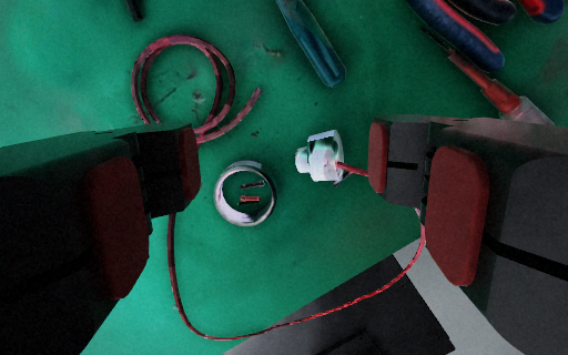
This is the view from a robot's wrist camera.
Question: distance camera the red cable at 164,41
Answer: Estimated at 0.202 meters.

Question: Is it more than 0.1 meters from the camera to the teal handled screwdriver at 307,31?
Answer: Yes

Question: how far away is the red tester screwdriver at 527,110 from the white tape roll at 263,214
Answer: approx 0.211 meters

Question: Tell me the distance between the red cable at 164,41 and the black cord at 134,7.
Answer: Just about 0.032 meters.

